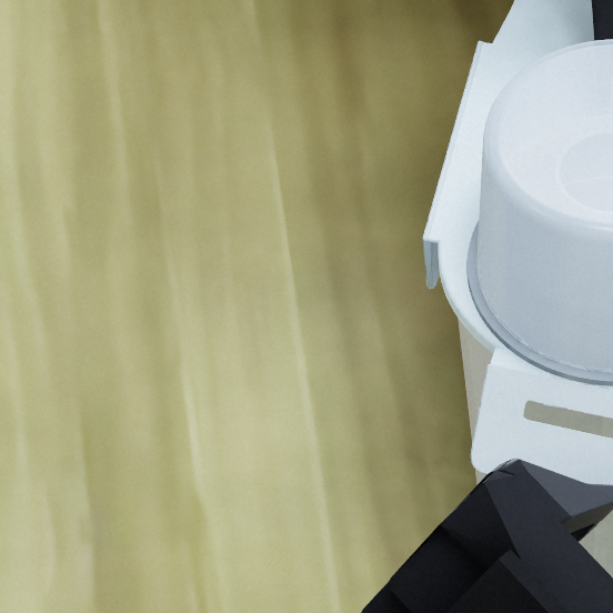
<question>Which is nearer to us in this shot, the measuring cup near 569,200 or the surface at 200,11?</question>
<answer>the measuring cup near 569,200</answer>
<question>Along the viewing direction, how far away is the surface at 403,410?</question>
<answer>73.3 centimeters</answer>
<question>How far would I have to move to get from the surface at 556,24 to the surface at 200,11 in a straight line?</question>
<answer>28.1 centimeters</answer>
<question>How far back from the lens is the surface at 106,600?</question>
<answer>69.7 centimeters</answer>
